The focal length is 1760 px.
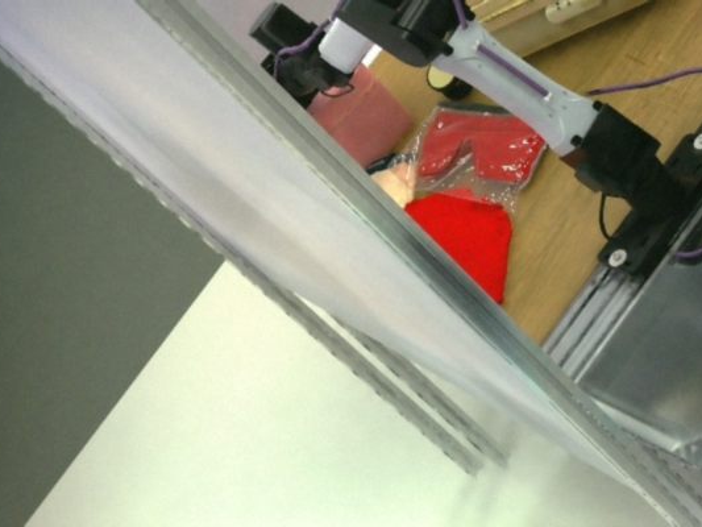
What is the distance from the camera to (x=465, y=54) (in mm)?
2036

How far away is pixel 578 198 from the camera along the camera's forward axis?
2.271 meters

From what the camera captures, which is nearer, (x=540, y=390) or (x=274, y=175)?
(x=540, y=390)

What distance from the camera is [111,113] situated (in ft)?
7.779

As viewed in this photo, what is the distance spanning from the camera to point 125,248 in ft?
14.500

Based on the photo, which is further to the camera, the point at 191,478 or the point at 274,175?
the point at 191,478

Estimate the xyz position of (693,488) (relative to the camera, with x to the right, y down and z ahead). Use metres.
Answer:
(0.426, 0.279, 2.190)

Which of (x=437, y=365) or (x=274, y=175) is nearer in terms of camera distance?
(x=274, y=175)

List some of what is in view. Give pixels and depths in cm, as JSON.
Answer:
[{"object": "clear plastic zip bag", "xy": [489, 136], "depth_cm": 241.0}]

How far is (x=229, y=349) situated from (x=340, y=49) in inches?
69.62

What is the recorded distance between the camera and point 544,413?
2055 mm

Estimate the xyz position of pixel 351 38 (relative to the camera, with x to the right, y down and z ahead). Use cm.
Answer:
(0.0, -27.6, 216.2)

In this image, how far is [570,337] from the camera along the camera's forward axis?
7.000 feet

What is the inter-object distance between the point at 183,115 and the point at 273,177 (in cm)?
13.3

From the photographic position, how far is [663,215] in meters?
2.105

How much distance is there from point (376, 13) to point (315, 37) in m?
0.285

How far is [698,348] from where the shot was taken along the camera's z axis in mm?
1994

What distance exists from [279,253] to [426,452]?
3.191 feet
